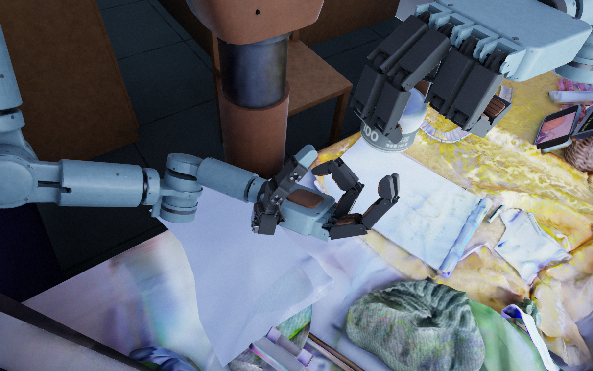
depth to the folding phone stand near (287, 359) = 44.4 centimeters
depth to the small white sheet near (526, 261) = 69.0 centimeters
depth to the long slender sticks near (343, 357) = 56.2 centimeters
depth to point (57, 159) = 162.5 centimeters
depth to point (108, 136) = 170.4 centimeters
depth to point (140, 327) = 57.3 centimeters
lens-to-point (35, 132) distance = 148.8 centimeters
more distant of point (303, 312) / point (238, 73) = point (238, 73)
